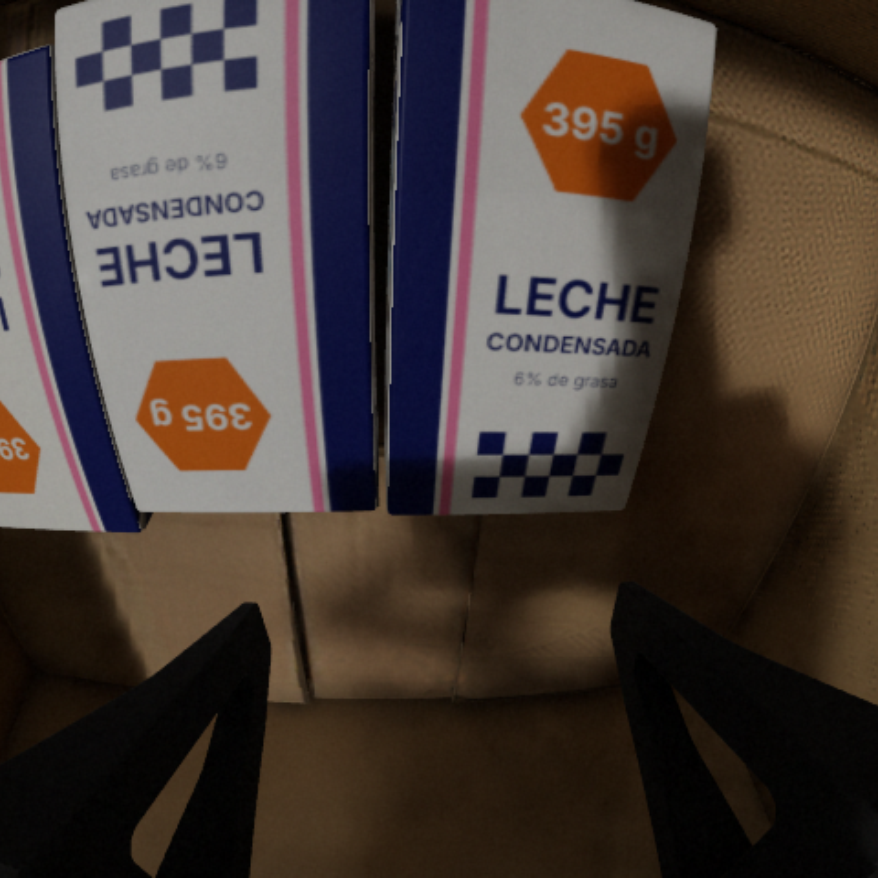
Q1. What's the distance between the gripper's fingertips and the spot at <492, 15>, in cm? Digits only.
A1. 11.4

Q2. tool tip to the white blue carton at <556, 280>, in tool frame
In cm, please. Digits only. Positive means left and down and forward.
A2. (-2.3, -6.1, 2.7)

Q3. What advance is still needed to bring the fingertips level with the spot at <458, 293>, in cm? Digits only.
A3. 2.6

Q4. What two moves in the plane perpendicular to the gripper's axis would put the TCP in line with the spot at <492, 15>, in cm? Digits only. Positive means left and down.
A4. (-0.9, -11.2)

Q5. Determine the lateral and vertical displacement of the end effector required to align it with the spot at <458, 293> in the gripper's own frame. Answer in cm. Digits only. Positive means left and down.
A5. (-0.4, -5.8)

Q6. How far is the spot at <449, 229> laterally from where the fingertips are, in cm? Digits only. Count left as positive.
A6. -0.2

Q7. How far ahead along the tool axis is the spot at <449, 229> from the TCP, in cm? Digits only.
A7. 2.5

